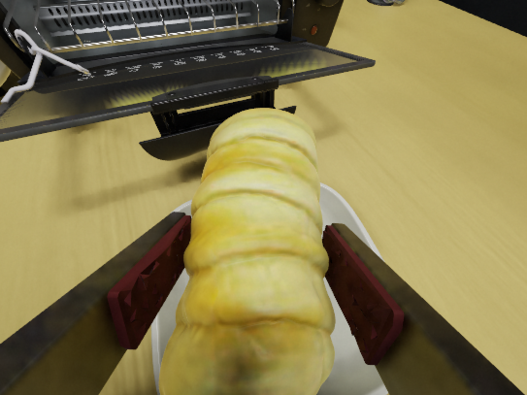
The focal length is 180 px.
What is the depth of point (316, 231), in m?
0.066
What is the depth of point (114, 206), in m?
0.152
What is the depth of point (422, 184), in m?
0.175
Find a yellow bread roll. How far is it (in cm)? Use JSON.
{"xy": [251, 363], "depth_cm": 4.4}
